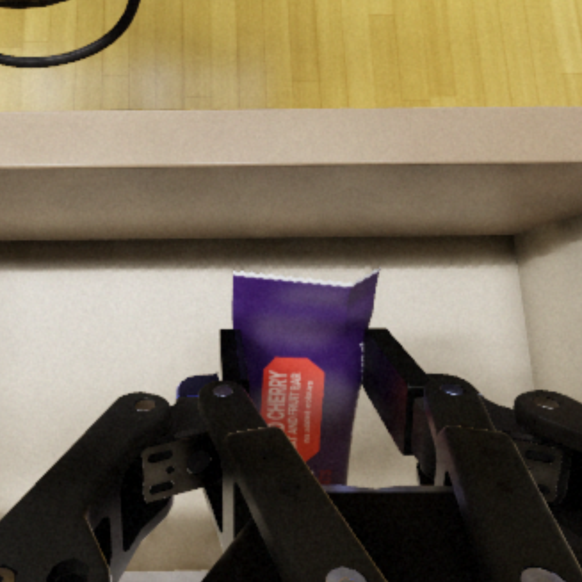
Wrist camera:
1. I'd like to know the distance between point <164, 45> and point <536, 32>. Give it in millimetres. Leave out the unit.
802
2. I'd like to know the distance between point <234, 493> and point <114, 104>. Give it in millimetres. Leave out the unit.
1004
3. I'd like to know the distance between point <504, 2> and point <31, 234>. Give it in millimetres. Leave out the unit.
1227
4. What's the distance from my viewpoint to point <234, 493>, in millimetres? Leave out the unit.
97
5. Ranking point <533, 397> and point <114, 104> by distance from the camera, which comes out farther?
point <114, 104>
